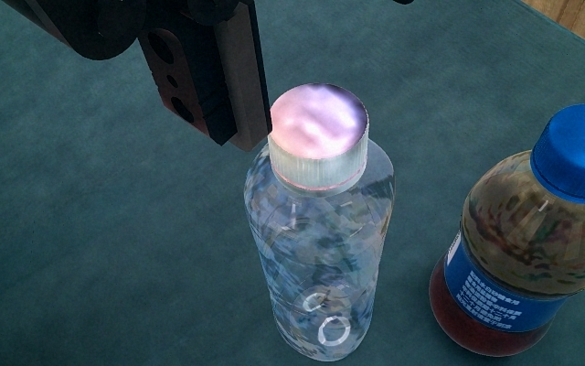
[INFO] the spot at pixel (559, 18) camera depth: 110.2cm.
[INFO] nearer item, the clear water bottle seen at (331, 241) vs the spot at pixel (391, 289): The clear water bottle seen at (331, 241).
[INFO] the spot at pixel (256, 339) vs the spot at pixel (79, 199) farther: The spot at pixel (79, 199).
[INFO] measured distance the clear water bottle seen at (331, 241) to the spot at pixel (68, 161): 27.8cm.
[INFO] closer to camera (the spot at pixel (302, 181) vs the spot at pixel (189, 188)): The spot at pixel (302, 181).
